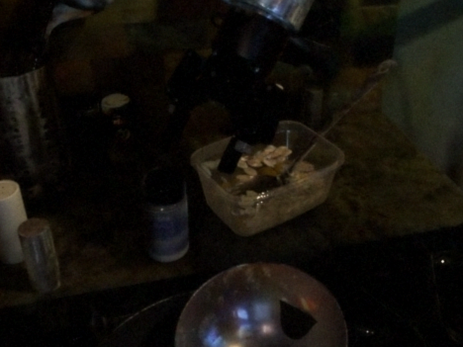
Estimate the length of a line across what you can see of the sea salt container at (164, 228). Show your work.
Physical span ≈ 4.6 cm
Endpoints: (145, 230), (187, 226)
Span in pixels = √((187 − 145)² + (230 − 226)²) = 42 px
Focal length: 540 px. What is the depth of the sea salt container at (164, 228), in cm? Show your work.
Depth = focal length × physical span / span in pixels = 540 × 4.6 / 42 = 59.1 cm
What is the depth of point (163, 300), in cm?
43.1
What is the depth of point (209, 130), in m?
0.850
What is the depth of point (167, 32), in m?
0.754
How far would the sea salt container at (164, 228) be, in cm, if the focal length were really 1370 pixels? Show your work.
Depth = focal length × physical span / span in pixels = 1370 × 4.6 / 42 = 150.0 cm
